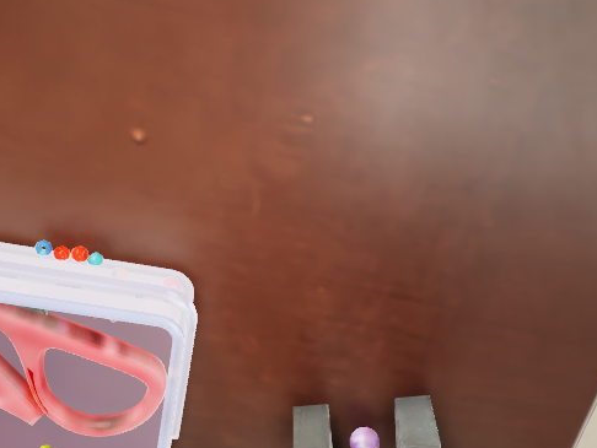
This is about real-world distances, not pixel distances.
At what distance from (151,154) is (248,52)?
1.04 inches

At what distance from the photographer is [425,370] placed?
0.556 ft

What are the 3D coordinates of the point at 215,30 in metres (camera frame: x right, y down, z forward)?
(-0.014, -0.033, 0.137)

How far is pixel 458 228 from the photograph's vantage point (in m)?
0.15

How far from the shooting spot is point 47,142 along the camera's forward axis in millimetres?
146

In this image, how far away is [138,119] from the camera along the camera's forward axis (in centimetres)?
14.4

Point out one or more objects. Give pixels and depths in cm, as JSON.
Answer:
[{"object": "small pink scissors", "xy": [84, 341], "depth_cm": 15.7}]

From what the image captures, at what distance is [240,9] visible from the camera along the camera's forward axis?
136mm

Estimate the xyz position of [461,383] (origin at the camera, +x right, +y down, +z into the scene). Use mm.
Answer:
(36, 35, 171)

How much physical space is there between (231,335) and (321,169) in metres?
0.04

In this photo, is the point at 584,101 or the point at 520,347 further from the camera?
the point at 520,347

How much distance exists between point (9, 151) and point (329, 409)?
3.38 inches

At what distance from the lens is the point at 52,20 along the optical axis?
0.14 metres

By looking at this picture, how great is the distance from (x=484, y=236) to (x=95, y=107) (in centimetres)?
7.8

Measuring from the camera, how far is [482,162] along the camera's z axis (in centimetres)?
14.8

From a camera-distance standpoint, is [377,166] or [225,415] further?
[225,415]

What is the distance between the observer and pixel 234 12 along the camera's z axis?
13.6 cm

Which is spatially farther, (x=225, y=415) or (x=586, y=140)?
(x=225, y=415)
